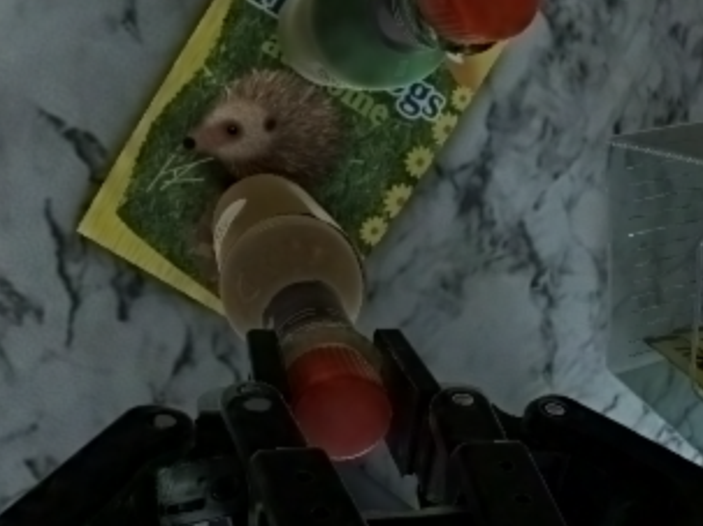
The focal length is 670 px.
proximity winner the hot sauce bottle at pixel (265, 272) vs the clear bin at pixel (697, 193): hot sauce bottle
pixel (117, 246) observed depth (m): 0.304
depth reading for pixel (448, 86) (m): 0.319
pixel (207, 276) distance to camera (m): 0.318
